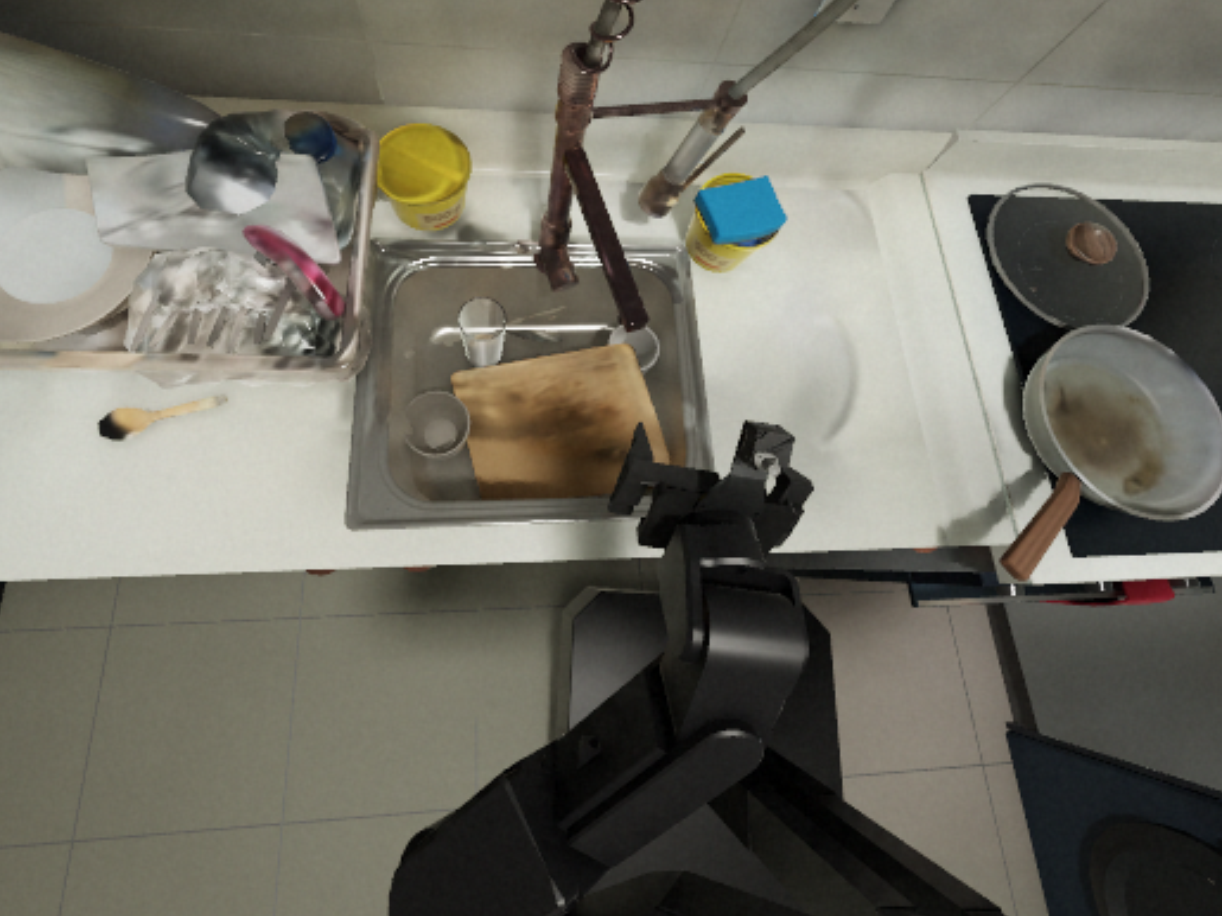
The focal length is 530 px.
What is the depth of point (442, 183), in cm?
67.3
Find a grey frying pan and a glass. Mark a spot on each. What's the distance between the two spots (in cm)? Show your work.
Grey frying pan: pixel (1133, 402), depth ≈ 71.7 cm
Glass: pixel (487, 323), depth ≈ 83.3 cm
Difference in the image plane ≈ 89.2 cm
Depth difference = 83.3 - 71.7 = 11.6 cm
Total distance = √(difference in the image plane² + depth difference²) = √(89.2² + 11.6²) = 90.0 cm
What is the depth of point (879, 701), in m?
1.45
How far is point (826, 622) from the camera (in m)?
1.50
